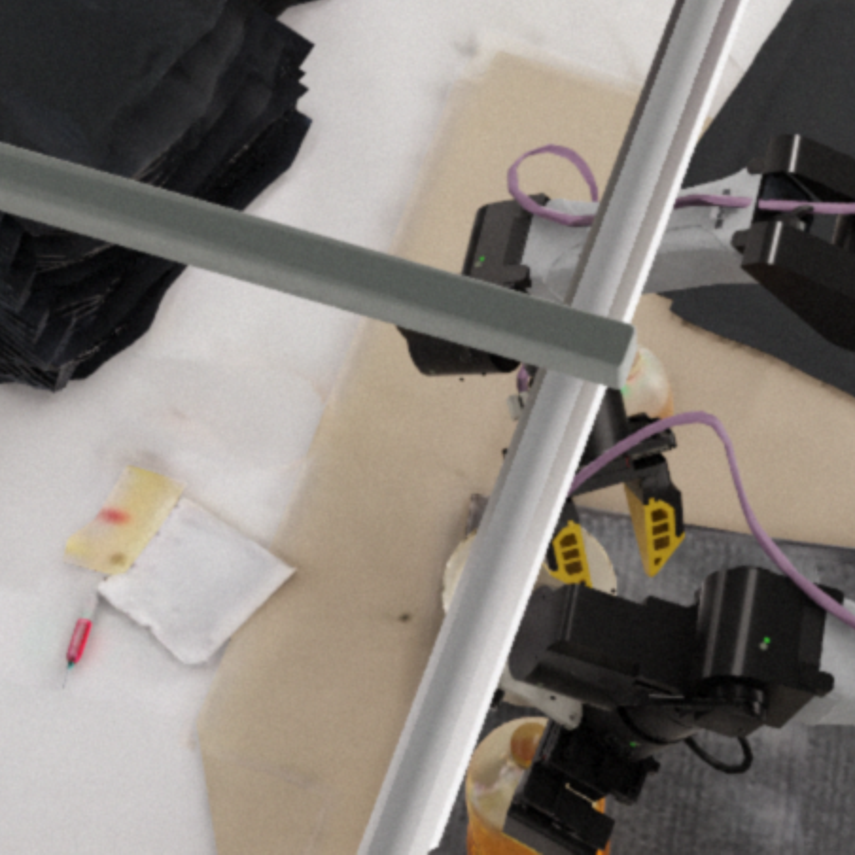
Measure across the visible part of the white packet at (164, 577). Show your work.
Real span ≈ 9.1 cm
Edges: (132, 618), (214, 516)
Span in the image = √((214 − 132)² + (618 − 516)²) = 131 px
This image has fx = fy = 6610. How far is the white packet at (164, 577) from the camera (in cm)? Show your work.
Distance = focal length × real span / span in the image = 6610 × 9.1 / 131 = 459.2 cm
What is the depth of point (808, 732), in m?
4.312
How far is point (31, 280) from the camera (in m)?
4.400
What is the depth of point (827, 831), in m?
4.278
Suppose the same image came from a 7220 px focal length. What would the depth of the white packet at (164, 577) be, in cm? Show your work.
Distance = focal length × real span / span in the image = 7220 × 9.1 / 131 = 501.5 cm
